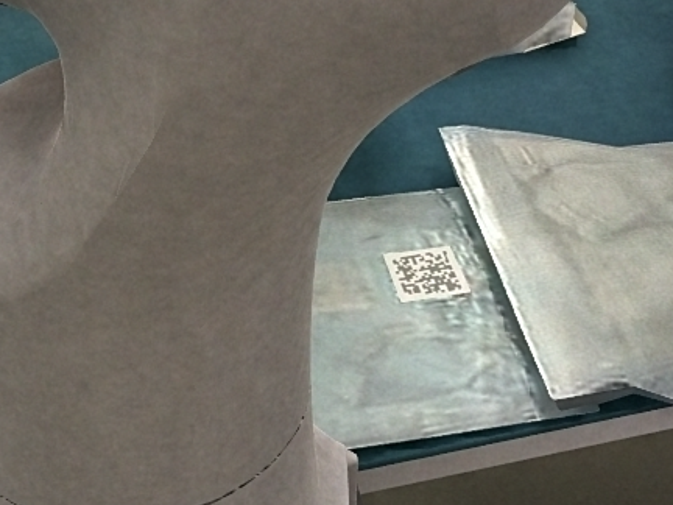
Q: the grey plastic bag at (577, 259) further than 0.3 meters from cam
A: yes
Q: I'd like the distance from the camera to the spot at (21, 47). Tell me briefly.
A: Approximately 0.858 meters.
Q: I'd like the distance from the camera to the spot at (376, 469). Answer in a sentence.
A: It's roughly 0.608 meters from the lens.
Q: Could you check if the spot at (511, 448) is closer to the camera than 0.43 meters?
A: no
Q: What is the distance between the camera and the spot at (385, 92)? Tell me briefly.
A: Depth: 0.281 meters.
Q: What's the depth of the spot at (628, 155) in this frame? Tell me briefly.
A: 0.744 meters.
